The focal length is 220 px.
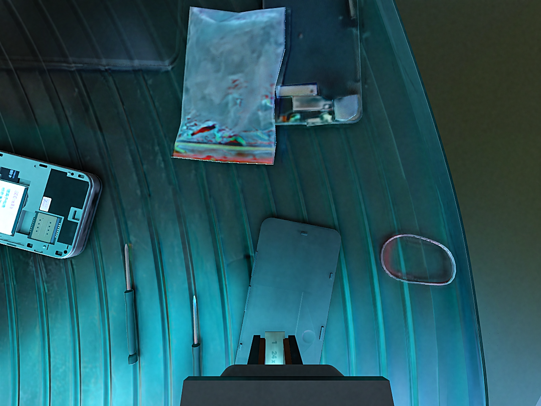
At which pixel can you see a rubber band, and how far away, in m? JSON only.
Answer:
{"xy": [381, 256], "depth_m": 0.149}

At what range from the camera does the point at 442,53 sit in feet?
0.517

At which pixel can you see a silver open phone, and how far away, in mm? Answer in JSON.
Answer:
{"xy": [59, 231], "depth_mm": 141}

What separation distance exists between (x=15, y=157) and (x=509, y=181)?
0.341m

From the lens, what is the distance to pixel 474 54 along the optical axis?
0.157m

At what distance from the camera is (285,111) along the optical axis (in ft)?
0.494

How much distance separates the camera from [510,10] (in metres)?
0.159

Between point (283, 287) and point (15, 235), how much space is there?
0.180 meters

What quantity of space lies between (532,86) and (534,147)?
0.149 feet

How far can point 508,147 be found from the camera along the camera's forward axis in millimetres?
155

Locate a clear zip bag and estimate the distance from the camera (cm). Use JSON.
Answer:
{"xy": [213, 89], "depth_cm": 14.8}

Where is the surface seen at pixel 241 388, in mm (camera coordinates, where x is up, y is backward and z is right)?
(-24, -28, -4)

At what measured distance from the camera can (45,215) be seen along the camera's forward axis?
142 millimetres

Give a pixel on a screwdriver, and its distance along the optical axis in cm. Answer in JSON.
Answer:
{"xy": [196, 358], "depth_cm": 14.3}

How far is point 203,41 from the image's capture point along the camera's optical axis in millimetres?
150

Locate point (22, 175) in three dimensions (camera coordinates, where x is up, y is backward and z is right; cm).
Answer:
(1.8, -14.3, -16.4)

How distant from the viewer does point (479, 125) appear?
155mm
